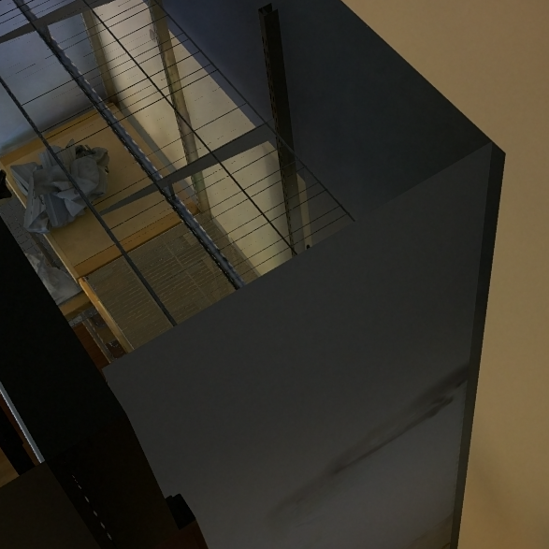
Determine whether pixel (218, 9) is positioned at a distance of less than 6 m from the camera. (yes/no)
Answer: Yes
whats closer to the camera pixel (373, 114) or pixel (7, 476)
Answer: Pixel (373, 114), I think.
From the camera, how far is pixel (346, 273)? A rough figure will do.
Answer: That's 1.6 m.
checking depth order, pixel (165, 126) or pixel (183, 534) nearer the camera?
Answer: That's pixel (183, 534).
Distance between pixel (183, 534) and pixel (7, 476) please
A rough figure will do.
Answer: They're about 2.5 m apart.
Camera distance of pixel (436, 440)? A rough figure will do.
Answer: Approximately 2.3 m.
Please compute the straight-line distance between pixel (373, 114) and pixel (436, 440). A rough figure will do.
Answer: Looks like 0.8 m.
